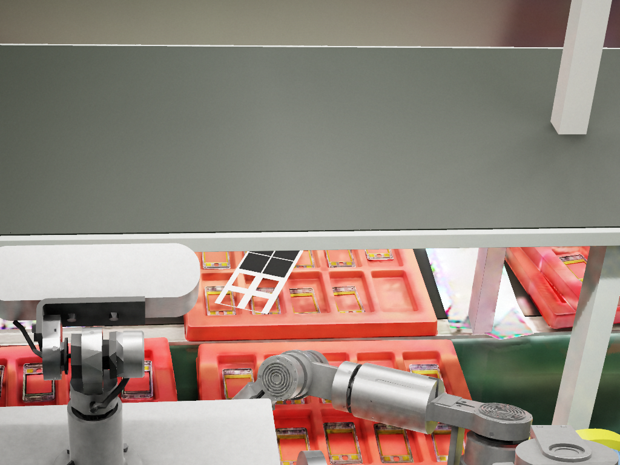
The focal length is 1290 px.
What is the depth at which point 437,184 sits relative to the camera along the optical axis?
1623 millimetres

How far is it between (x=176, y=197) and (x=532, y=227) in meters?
0.43

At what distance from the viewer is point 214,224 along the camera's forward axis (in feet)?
4.95

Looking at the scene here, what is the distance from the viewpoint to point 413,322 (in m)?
2.17

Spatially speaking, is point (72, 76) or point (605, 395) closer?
point (72, 76)

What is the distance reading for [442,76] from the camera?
190.8cm

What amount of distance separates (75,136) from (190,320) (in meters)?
0.54

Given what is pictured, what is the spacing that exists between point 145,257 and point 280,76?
97.7 cm

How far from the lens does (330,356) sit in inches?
82.74

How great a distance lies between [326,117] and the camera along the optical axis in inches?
69.59

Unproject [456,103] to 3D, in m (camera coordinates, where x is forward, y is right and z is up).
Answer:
(1.832, 0.209, 0.184)

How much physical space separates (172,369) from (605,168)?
78.6 cm

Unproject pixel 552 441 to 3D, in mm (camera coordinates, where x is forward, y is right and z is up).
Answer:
(1081, 203, -175)

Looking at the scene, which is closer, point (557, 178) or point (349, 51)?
point (557, 178)

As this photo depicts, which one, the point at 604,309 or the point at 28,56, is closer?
the point at 604,309

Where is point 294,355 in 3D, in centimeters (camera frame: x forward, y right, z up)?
(146.2, -1.8, -13.9)

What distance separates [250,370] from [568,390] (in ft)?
1.81

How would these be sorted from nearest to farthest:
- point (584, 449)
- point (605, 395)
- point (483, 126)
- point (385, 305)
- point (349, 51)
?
point (584, 449)
point (483, 126)
point (349, 51)
point (605, 395)
point (385, 305)

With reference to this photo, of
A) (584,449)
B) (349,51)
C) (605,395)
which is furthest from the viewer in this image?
(605,395)

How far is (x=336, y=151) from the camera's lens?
5.525 ft

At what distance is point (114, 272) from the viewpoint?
92.4 centimetres

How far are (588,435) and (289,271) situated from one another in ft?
2.59

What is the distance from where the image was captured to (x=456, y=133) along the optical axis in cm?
175.0
